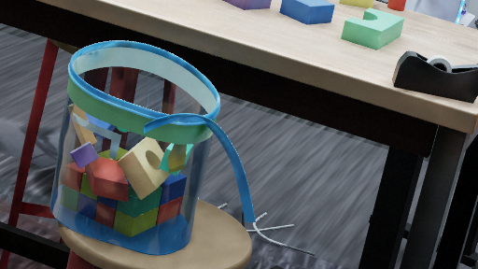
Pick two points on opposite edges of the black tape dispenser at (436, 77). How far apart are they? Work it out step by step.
Actual size ~ 7.0 cm
Opposite edges: (433, 95), (441, 55)
Size in the image = sqrt((441 - 433)**2 + (95 - 55)**2) = 41 px
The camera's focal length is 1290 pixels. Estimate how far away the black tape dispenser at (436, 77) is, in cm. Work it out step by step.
Depth = focal length * actual size / size in the image = 1290 * 7.0 / 41 = 220.2 cm
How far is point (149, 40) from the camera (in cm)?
236.7
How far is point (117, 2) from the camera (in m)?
2.366
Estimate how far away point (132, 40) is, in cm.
238.0
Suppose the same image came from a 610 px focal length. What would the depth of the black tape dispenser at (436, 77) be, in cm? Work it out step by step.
Depth = focal length * actual size / size in the image = 610 * 7.0 / 41 = 104.1 cm
